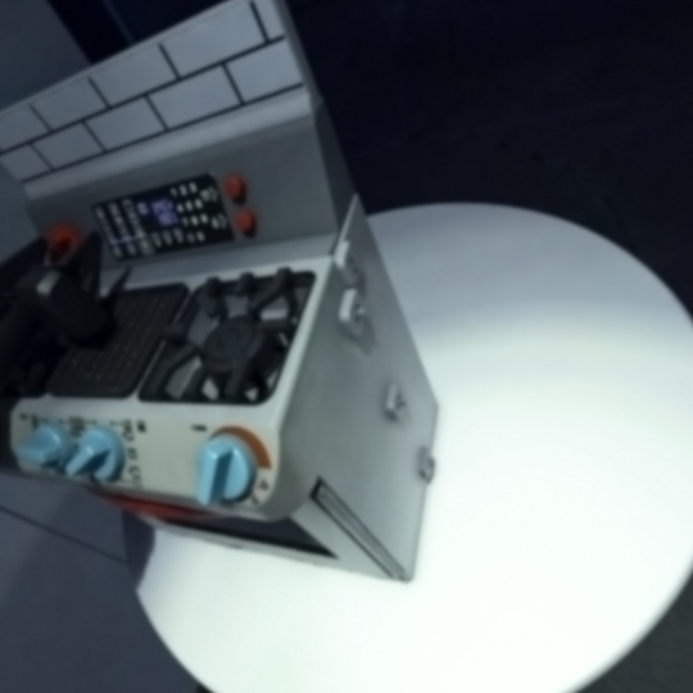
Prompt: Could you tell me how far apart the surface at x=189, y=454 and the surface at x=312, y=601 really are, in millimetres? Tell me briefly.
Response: That's roughly 353 millimeters.

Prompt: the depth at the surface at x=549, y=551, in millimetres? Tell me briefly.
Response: I'd estimate 508 millimeters.

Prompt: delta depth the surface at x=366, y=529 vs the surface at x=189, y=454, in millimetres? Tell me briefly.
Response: Around 100 millimeters deeper.

